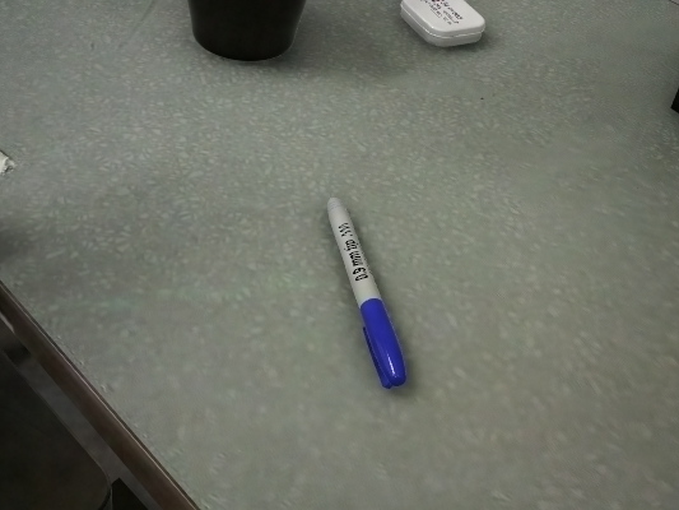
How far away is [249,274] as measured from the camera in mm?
517

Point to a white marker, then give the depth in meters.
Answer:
(334,209), 0.549 meters

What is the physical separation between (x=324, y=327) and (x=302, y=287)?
3.0 cm

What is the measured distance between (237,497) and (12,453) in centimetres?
9.4

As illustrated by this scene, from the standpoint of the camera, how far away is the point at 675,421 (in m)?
0.477

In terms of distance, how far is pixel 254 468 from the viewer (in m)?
0.426

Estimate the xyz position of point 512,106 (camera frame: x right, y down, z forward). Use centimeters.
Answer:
(11.8, -10.1, 67.5)

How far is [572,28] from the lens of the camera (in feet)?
2.535

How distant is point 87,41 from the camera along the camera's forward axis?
2.195 ft

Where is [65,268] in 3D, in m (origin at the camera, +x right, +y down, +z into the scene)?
(-0.139, 0.007, 0.503)

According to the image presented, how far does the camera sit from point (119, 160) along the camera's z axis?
576 millimetres

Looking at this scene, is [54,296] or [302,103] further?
[302,103]

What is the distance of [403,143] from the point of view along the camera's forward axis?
0.625 m

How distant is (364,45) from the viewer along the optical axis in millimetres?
712

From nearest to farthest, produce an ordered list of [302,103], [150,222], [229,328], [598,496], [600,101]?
[598,496], [229,328], [150,222], [302,103], [600,101]

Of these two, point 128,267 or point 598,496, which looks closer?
point 598,496

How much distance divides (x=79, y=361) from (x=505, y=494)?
20.2 centimetres

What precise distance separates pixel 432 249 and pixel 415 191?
0.051 m
